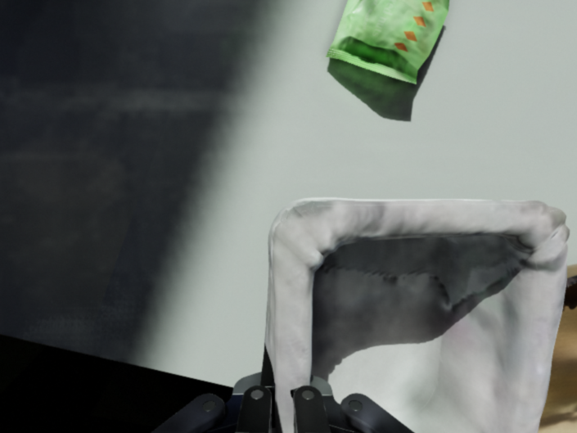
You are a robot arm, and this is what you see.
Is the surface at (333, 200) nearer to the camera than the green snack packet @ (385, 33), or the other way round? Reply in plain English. For the green snack packet @ (385, 33) versus the surface at (333, 200), closer to the camera is the surface at (333, 200).
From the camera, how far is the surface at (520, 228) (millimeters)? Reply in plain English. The range from the camera to the surface at (520, 228) is 144 mm.
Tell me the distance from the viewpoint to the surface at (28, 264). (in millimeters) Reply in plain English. The z-distance from the camera to the surface at (28, 264) is 251 mm.
